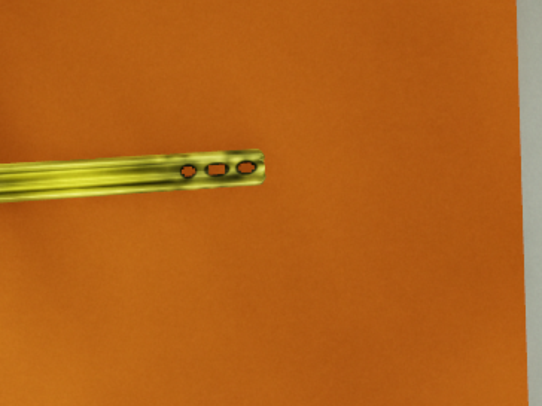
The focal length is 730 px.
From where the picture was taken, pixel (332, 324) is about 283mm away.
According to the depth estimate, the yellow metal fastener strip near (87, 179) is 257mm from the camera.
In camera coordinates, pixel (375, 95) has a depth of 284mm.
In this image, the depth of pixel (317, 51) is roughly 278mm.
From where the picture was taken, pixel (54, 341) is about 259mm away.
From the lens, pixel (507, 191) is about 298mm away.
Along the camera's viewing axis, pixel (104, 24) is 259mm out.
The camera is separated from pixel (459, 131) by 293mm.
